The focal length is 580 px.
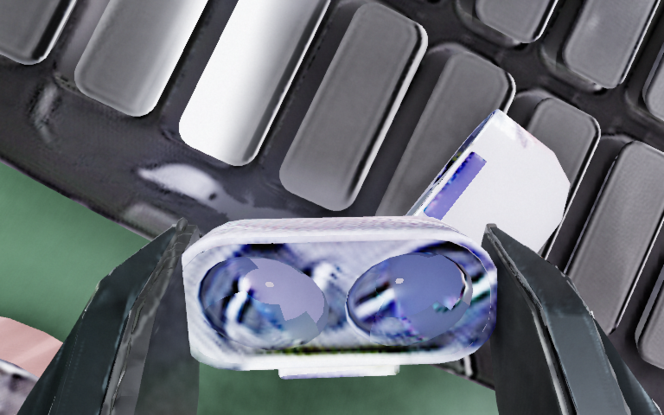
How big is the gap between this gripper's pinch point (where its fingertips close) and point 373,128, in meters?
0.067

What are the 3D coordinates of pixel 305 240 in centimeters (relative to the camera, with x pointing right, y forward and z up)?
(-0.4, 9.7, -0.6)

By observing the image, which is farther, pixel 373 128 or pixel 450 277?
pixel 373 128

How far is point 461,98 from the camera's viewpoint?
17.5cm

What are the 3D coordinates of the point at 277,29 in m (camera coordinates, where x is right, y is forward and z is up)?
(-0.016, 0.167, 0.051)

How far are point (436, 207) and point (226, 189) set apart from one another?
6.3 centimetres

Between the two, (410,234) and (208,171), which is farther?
(208,171)

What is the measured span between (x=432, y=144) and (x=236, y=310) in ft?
0.299

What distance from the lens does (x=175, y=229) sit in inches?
4.21

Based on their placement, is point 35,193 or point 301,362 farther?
point 35,193

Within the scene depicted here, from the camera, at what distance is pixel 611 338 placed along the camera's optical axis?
193 millimetres

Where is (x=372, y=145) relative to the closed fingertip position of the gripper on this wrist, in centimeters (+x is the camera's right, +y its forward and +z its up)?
(1.1, 6.0, 2.3)

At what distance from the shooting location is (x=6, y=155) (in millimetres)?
159

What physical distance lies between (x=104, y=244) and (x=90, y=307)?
0.482ft

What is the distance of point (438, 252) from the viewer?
0.324ft

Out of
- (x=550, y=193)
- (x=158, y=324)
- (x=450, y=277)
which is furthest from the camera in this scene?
(x=550, y=193)

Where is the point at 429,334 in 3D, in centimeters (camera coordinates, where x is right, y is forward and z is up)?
(1.7, 10.2, -2.2)

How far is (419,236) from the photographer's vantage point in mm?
98

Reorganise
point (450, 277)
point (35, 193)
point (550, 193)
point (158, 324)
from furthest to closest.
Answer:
point (35, 193)
point (550, 193)
point (450, 277)
point (158, 324)

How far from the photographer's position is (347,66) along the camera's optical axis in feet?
0.559

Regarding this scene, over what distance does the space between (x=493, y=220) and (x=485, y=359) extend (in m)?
0.055

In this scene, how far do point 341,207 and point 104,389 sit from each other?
0.345 ft

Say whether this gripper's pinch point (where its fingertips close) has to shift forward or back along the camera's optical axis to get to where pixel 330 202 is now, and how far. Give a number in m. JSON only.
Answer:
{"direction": "forward", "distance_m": 0.058}

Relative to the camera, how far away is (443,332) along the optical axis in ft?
0.329

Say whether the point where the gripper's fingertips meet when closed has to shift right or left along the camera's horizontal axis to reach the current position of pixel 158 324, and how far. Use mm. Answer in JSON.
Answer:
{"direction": "left", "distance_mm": 26}

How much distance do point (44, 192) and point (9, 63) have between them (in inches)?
2.57

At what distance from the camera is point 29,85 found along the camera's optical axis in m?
0.165
